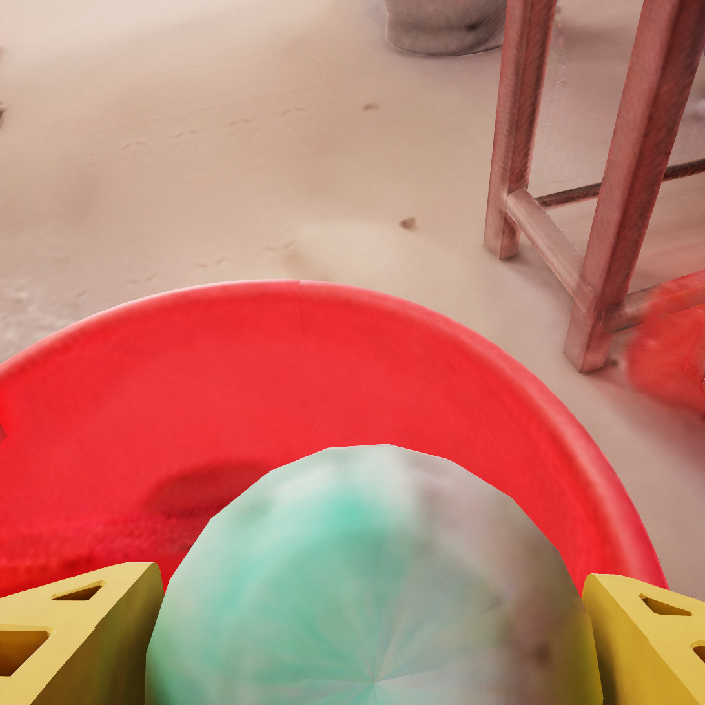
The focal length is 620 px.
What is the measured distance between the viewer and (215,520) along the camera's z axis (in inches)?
3.16

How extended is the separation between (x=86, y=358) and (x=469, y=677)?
0.926ft

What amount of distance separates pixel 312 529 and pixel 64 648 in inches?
1.12

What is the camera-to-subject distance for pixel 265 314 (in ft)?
1.040

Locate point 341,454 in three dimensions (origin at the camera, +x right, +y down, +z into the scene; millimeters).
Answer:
(-1, 14, 83)

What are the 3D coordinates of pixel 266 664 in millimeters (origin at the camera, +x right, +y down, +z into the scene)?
(-10, 35, 69)

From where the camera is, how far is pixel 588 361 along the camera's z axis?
0.612 meters

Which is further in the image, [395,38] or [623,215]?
[395,38]

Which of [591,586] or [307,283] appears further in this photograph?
[307,283]

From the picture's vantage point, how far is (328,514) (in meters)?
0.074

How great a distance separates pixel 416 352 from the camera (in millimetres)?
295

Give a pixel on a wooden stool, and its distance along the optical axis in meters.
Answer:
(655, 95), 0.413 meters

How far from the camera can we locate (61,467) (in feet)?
1.056

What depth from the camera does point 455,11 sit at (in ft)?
3.699

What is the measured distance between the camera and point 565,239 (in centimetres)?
60.7

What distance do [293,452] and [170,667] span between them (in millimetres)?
299

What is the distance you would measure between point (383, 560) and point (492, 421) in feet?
0.695

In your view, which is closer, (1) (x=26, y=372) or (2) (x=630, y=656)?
(2) (x=630, y=656)
